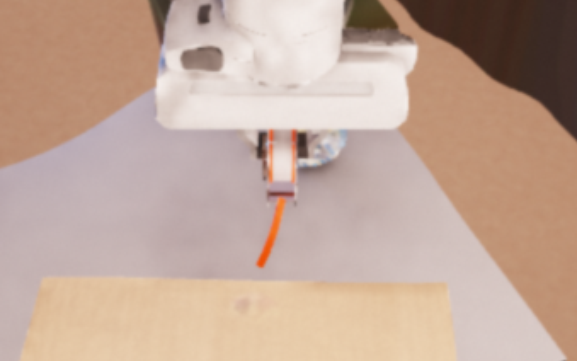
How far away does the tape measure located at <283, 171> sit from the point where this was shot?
Approx. 29.6in
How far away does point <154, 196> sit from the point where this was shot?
Approx. 33.6in
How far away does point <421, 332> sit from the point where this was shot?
Approx. 24.1in
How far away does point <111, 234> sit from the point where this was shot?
Approx. 32.5in
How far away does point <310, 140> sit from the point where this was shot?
Approx. 30.0in
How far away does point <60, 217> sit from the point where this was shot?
Approx. 33.0in
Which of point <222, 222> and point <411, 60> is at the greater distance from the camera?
Point <222, 222>
